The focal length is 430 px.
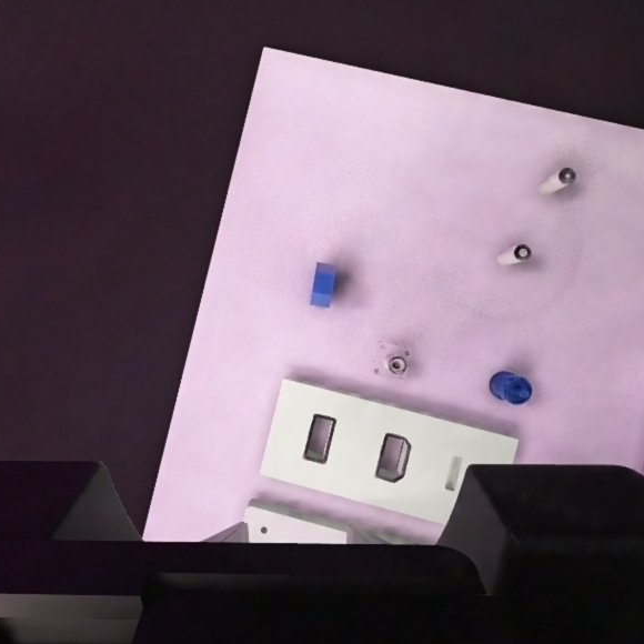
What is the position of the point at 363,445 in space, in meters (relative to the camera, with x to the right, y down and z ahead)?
(0.020, 0.060, 0.214)

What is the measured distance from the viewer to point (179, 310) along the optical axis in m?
0.224

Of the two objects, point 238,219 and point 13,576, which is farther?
point 238,219

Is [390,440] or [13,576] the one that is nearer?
[13,576]

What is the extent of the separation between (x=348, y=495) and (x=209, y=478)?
2.79 inches

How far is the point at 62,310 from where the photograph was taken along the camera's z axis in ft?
0.730

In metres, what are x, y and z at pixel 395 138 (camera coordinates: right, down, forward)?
(0.037, -0.093, 0.219)

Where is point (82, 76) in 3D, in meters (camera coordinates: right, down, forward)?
(-0.129, -0.132, 0.219)

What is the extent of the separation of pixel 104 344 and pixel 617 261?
0.264 m

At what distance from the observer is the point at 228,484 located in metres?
0.221

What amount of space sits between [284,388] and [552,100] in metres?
0.199

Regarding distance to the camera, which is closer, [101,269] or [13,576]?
[13,576]

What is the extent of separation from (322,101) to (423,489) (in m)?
0.198

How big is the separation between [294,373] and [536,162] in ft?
0.524

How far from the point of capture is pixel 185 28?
0.722 ft

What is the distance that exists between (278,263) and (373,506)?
0.434ft

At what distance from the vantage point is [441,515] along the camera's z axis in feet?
0.708

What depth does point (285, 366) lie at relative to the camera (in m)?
0.220

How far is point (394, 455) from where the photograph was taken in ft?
0.742

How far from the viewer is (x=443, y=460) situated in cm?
21.5

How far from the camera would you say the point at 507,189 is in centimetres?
22.1
